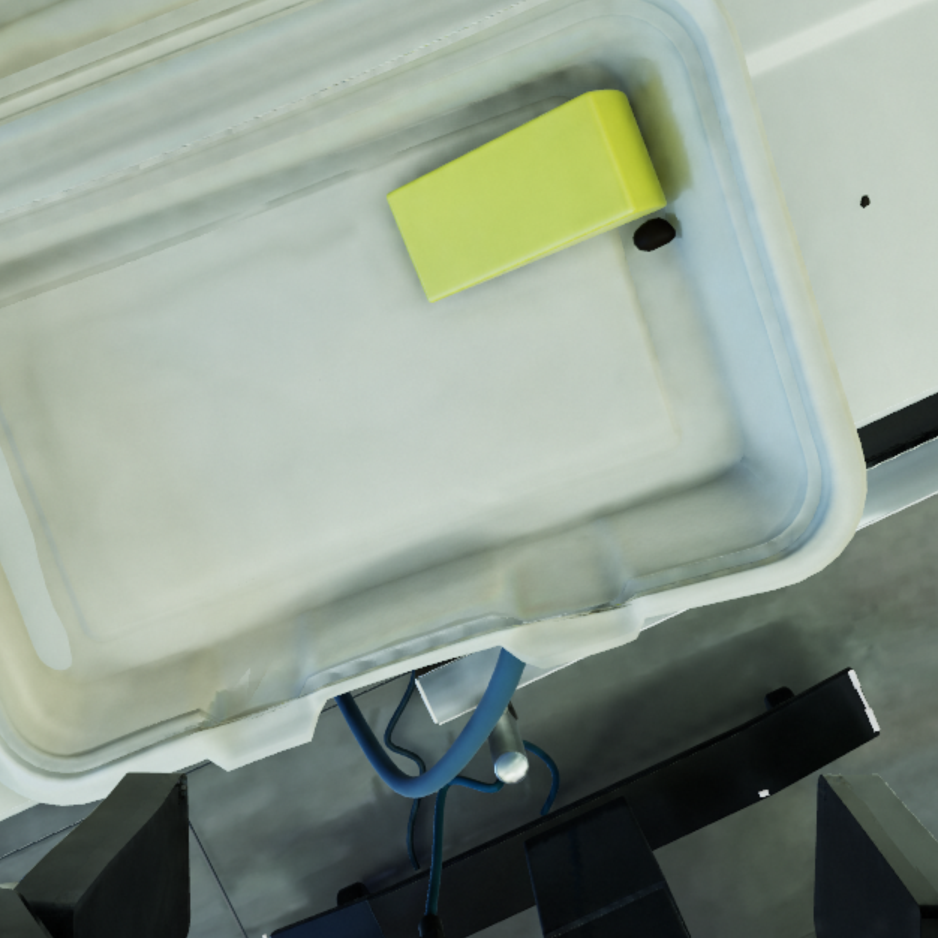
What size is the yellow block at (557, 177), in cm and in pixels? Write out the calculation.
Actual size: about 6.2 cm
Opposite edges: (404, 241), (644, 142)
Size in the image = sqrt((644 - 404)^2 + (241 - 142)^2) = 260 px
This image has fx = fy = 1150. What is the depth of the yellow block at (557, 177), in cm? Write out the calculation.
Depth = focal length * actual size / size in the image = 1150 * 6.2 / 260 = 27.4 cm
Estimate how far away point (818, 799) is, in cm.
14.4
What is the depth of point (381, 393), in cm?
29.4
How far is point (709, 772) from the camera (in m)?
1.086
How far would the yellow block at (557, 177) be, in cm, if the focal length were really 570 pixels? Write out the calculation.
Depth = focal length * actual size / size in the image = 570 * 6.2 / 260 = 13.6 cm
